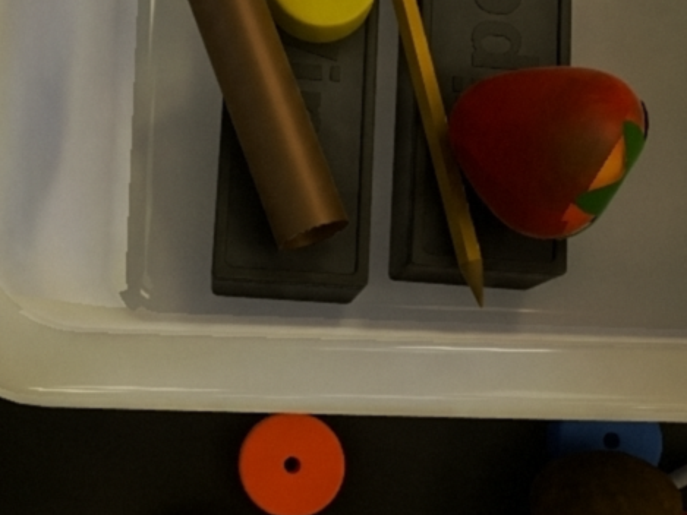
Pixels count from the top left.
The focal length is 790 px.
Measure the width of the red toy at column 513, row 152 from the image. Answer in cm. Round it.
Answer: I'd estimate 5 cm.
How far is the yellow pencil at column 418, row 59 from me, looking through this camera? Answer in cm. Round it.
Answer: Maybe 24 cm.
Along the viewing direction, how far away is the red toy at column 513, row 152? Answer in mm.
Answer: Looks like 208 mm.
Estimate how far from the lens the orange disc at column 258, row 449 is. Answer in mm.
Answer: Roughly 252 mm.
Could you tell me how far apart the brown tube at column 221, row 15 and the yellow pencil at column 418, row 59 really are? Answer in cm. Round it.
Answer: They're about 6 cm apart.
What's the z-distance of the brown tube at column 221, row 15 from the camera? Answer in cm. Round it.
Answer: The camera is 22 cm from the brown tube at column 221, row 15.
